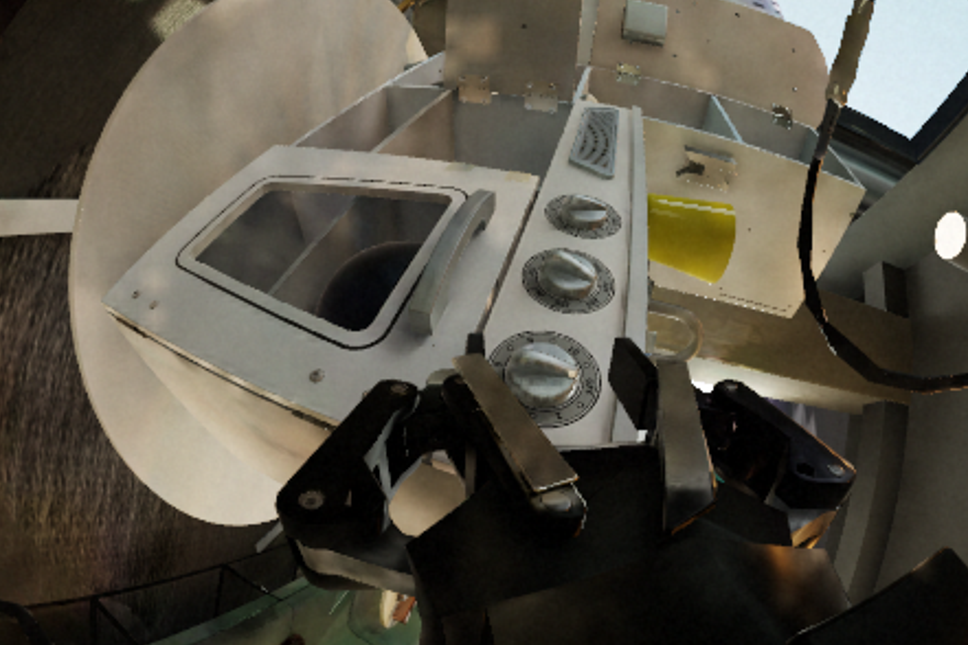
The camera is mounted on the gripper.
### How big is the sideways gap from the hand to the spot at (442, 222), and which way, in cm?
Left: 6 centimeters

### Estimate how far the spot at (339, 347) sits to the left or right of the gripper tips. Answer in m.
Left: 0.11 meters

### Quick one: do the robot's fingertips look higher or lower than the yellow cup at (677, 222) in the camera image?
Lower

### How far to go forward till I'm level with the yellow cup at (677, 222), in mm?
169 millimeters

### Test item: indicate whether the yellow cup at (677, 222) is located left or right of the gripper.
Right

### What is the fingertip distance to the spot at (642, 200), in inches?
8 inches

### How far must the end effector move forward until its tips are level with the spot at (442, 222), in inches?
5 inches

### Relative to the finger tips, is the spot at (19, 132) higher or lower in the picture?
Higher

